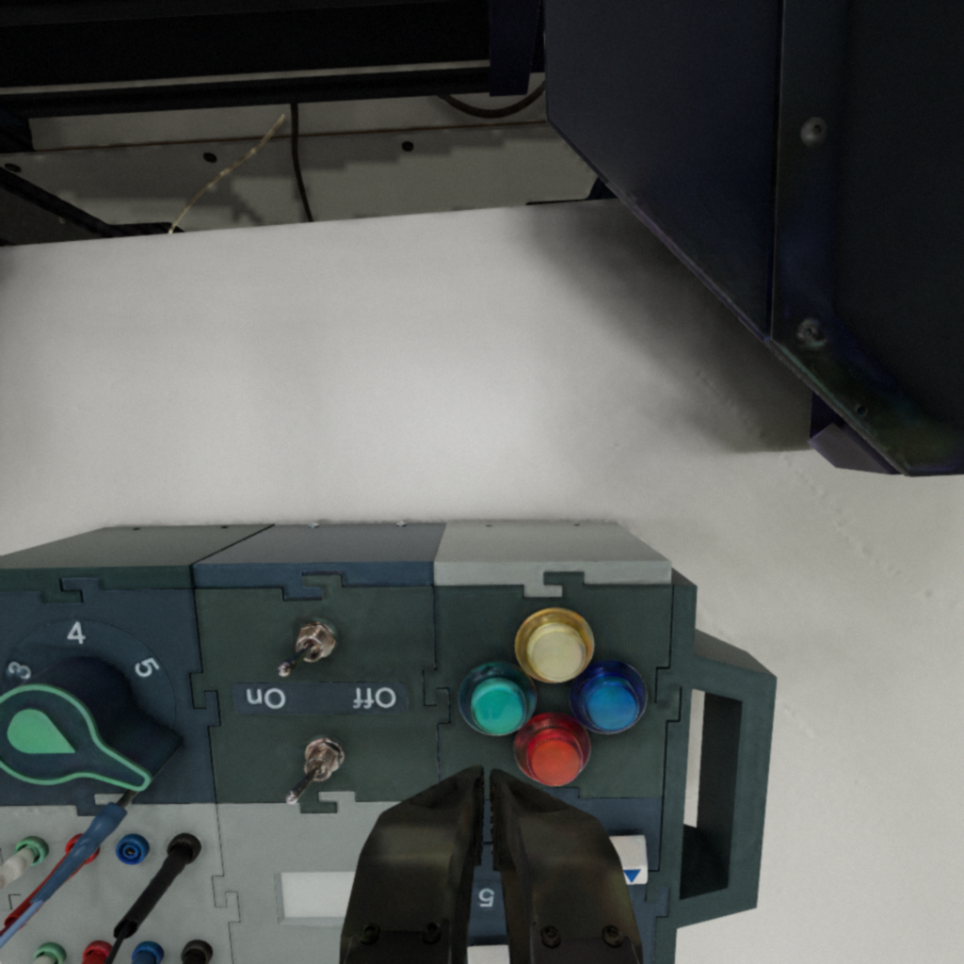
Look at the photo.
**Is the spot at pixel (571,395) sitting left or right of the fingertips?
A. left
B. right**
B

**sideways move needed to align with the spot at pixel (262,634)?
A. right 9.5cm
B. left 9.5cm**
B

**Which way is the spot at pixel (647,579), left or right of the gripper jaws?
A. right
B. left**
A

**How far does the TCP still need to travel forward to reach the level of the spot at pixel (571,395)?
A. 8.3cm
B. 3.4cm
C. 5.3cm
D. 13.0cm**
A

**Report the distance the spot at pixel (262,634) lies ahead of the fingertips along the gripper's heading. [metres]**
0.025m.

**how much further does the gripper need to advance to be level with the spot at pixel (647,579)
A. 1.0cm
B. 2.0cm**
B

